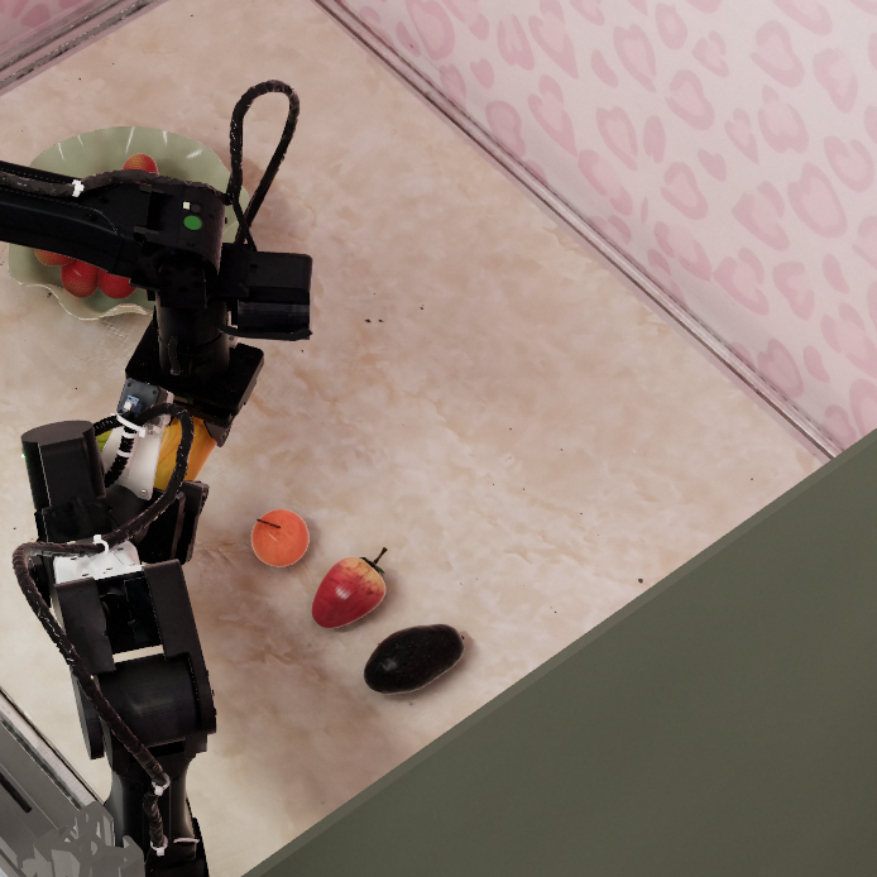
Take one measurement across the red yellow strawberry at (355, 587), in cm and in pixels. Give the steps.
Real size ≈ 6.3 cm
Opposite edges: (312, 602), (382, 579)
Size in pixels = √((382 − 312)² + (602 − 579)²) = 74 px
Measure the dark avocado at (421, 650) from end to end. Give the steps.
Real size ≈ 9.1 cm
Opposite edges: (367, 686), (456, 628)
Size in pixels = √((456 − 367)² + (686 − 628)²) = 106 px
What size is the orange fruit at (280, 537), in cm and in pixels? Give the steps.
Real size ≈ 5.0 cm
Opposite edges: (280, 509), (280, 567)
Size in pixels = 567 − 509 = 58 px
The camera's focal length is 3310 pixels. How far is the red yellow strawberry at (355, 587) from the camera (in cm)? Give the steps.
Depth = focal length × real size / size in pixels = 3310 × 6.3 / 74 = 281.8 cm
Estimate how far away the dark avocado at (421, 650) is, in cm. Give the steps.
Depth = focal length × real size / size in pixels = 3310 × 9.1 / 106 = 284.2 cm
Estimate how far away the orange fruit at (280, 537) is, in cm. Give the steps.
Depth = focal length × real size / size in pixels = 3310 × 5.0 / 58 = 285.3 cm
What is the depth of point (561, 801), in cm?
185.3
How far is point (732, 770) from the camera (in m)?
2.003
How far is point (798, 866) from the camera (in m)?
2.210
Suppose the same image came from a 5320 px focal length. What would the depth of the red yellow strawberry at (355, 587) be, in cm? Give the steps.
Depth = focal length × real size / size in pixels = 5320 × 6.3 / 74 = 452.9 cm
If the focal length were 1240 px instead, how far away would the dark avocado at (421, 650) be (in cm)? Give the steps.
Depth = focal length × real size / size in pixels = 1240 × 9.1 / 106 = 106.5 cm
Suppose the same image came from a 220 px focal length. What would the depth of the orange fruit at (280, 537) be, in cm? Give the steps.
Depth = focal length × real size / size in pixels = 220 × 5.0 / 58 = 19.0 cm
